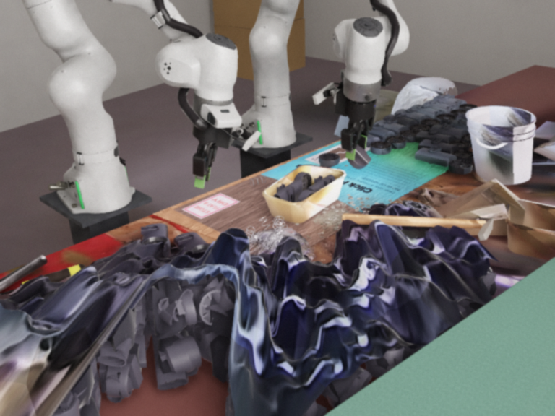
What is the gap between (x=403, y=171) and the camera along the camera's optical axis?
6.236 feet

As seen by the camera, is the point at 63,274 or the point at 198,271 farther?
the point at 63,274

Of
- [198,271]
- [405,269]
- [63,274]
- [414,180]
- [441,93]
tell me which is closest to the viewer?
[198,271]

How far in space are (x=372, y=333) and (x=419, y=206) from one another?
0.486 metres

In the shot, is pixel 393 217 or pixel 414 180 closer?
pixel 393 217

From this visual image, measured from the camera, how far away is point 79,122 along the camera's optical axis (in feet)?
5.263

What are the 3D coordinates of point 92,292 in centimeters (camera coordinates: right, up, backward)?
(-31.4, -14.3, -114.2)

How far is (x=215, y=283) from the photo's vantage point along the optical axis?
3.763 feet

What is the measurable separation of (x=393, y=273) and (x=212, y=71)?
57.6cm

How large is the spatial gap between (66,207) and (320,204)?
26.15 inches

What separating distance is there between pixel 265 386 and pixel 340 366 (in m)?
0.123

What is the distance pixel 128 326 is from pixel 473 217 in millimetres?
818

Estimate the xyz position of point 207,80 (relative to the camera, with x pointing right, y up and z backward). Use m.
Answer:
(-0.153, 0.277, -1.459)

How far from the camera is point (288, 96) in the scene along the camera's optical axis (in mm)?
2074

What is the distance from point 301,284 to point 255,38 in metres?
0.874

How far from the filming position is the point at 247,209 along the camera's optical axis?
171.6cm

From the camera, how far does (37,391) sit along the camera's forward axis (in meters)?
0.946

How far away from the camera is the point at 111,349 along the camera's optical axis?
1.055 meters

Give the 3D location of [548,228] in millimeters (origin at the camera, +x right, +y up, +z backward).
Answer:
(617, -47, -1530)

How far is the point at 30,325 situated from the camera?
1028 millimetres

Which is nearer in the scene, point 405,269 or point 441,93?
point 405,269

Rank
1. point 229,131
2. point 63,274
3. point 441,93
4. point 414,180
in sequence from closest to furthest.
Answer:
point 63,274 → point 229,131 → point 414,180 → point 441,93

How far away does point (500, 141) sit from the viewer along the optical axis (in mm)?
1711
